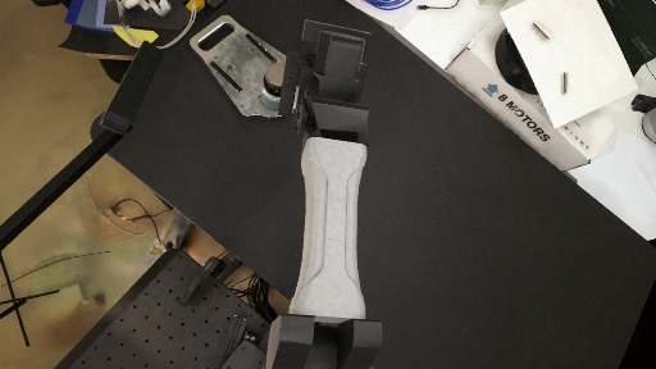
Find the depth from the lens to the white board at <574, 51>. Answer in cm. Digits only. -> 93.6
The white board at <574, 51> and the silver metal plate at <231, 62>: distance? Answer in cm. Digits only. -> 80.2
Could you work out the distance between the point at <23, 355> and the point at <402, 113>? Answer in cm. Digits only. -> 145.8
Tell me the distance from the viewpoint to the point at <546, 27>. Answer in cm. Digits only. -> 93.8
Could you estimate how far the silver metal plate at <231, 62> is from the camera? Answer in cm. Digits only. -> 92.7
